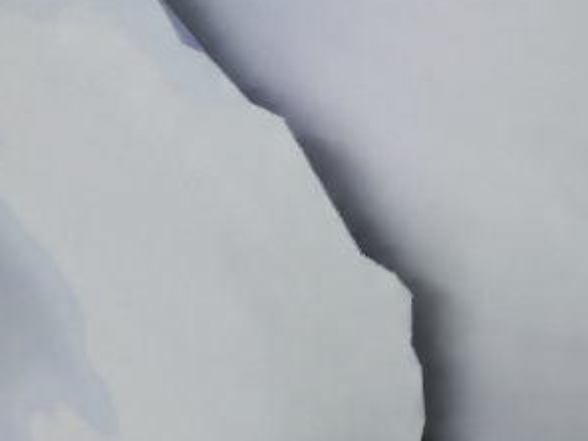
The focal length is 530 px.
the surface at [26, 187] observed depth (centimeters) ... 14.6
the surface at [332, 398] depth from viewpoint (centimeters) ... 9.4
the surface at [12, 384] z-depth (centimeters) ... 20.5
